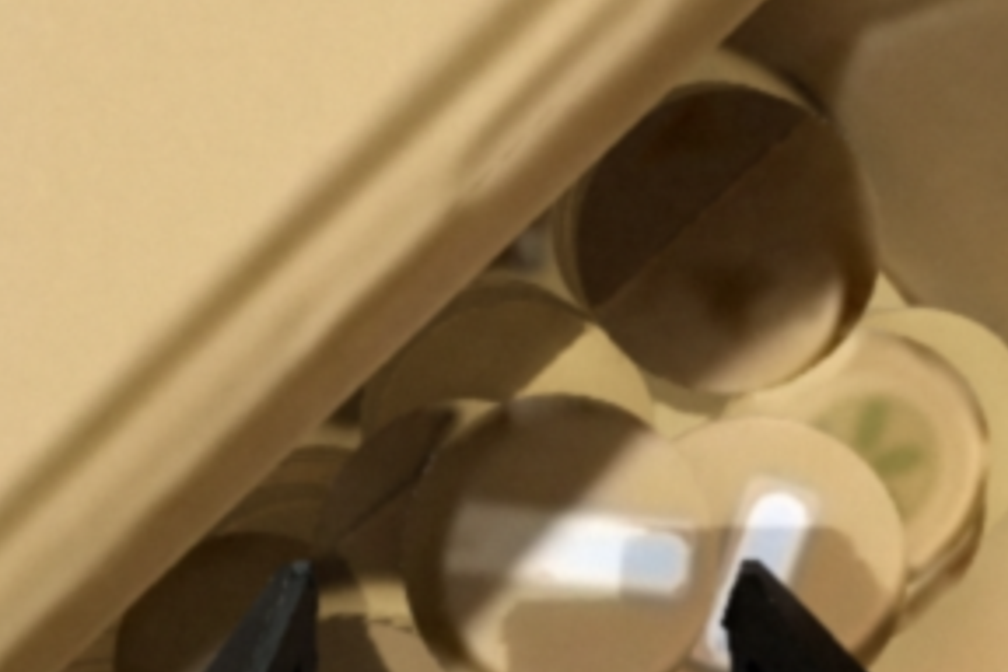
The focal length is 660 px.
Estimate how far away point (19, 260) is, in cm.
8.0
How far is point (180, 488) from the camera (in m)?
0.07
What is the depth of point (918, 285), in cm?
14.6
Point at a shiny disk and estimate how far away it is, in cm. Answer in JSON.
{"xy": [547, 558], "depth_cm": 11.4}
